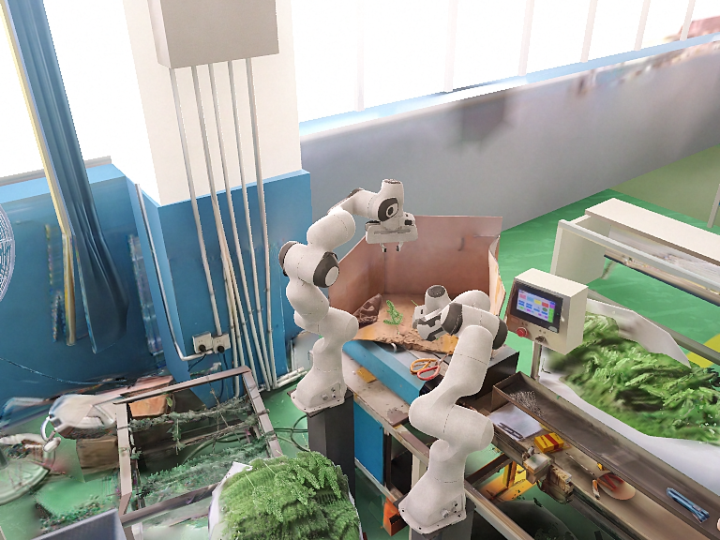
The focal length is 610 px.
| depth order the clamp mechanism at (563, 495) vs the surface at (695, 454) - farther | The surface at (695, 454) |
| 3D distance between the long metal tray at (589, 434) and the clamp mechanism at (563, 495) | 0.8 feet |
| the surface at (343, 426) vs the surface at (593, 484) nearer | The surface at (593, 484) |
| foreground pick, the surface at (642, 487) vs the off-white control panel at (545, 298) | The surface at (642, 487) |
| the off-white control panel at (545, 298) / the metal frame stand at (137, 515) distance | 5.7 feet |
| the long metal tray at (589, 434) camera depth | 7.1 feet |
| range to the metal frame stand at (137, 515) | 7.5 feet |
